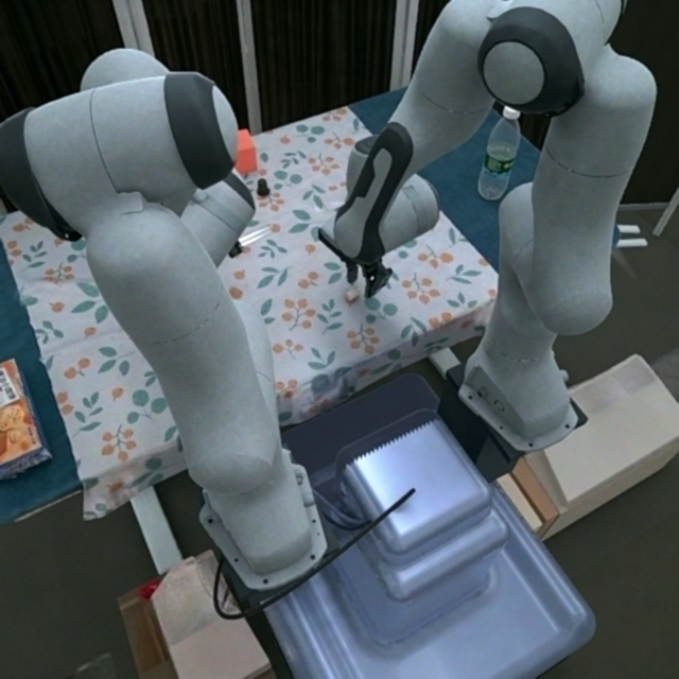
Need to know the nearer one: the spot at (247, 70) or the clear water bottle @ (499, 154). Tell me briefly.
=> The closer one is the clear water bottle @ (499, 154).
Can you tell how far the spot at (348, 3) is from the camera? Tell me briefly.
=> I'd say 5.8ft.
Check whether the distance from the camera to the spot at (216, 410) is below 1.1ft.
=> No.
